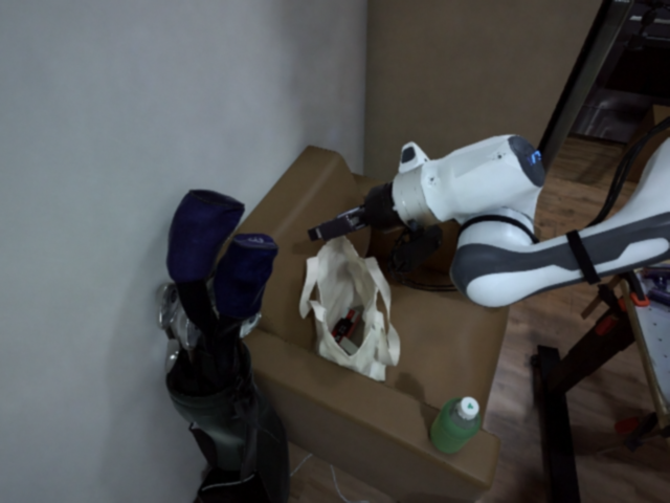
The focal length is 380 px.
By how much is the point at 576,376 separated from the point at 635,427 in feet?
1.44

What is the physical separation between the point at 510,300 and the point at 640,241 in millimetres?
145

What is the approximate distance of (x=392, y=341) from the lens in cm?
108.6

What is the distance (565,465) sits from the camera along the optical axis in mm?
1282

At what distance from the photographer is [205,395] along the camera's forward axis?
0.86m

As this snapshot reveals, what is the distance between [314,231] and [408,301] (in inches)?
28.38

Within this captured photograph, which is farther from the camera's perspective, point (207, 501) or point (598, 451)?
point (207, 501)

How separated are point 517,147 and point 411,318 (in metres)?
0.84

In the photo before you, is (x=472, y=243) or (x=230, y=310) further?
(x=230, y=310)

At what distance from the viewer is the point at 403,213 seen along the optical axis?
53.7cm

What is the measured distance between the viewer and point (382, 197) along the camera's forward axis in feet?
1.84

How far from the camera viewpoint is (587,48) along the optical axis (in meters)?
1.16

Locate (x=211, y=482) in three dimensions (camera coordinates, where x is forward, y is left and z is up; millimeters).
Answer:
(1029, 331, -621)

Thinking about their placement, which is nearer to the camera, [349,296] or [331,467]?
[349,296]

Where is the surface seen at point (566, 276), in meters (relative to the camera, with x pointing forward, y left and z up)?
(0.437, -0.265, -0.028)

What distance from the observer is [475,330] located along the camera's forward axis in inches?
46.64

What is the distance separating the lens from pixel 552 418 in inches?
54.23
